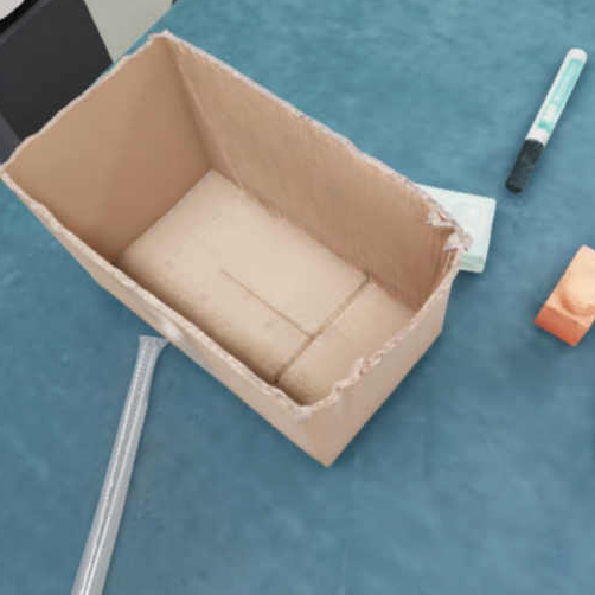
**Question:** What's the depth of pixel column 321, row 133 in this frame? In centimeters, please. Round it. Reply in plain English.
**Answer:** 38 cm from the camera.

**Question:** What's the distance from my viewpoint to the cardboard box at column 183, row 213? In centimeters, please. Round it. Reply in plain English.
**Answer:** Estimated at 54 cm.

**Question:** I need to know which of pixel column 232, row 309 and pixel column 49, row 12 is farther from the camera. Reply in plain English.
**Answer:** Looks like pixel column 49, row 12.

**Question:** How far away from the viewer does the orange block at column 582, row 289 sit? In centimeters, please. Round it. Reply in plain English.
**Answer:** Roughly 44 cm.

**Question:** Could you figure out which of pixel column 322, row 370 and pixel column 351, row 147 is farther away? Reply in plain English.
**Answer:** That would be pixel column 322, row 370.

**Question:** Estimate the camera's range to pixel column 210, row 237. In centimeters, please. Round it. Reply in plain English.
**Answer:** Approximately 53 cm.

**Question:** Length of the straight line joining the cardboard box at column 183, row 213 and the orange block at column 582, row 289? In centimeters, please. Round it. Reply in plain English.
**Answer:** About 30 cm, straight-line.

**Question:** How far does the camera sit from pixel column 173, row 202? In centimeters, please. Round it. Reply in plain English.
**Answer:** 54 cm or so.

